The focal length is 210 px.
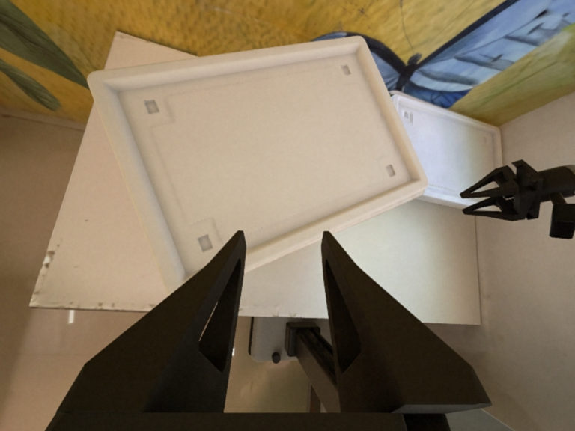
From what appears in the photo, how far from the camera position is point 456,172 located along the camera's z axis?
0.673m

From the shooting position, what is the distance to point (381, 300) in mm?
64

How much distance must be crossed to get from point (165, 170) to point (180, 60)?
162mm

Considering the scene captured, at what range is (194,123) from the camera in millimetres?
296

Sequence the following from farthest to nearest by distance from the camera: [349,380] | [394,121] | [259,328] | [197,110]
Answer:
[259,328], [394,121], [197,110], [349,380]

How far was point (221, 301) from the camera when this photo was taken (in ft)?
0.326

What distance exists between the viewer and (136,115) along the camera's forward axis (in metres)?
0.280

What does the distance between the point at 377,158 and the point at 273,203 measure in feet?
0.691

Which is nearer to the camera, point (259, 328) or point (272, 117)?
point (272, 117)

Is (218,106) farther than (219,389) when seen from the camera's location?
Yes

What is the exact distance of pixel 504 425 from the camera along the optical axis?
1.048 feet

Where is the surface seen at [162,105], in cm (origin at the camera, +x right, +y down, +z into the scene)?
(-17.7, -15.5, 29.0)

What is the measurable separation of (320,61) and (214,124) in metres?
0.230

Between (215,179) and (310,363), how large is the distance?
79.5 centimetres

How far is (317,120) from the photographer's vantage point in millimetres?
348

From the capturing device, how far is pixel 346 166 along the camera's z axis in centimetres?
34.9

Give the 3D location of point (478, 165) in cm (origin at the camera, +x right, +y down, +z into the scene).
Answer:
(65.3, -17.1, 70.3)
